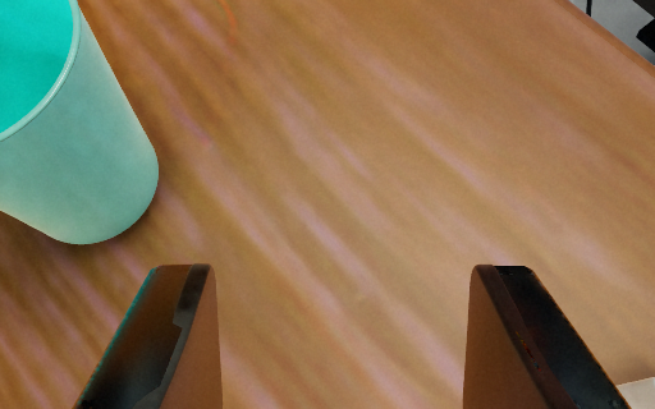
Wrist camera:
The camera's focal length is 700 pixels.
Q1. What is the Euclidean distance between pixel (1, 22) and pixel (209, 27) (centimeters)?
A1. It comes to 7 cm.

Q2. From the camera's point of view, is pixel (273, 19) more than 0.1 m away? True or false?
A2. true

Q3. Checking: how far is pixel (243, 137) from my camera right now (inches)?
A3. The depth is 8 in.

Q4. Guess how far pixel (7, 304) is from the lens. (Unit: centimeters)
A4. It's about 19 cm away.

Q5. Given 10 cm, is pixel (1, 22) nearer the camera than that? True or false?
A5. false

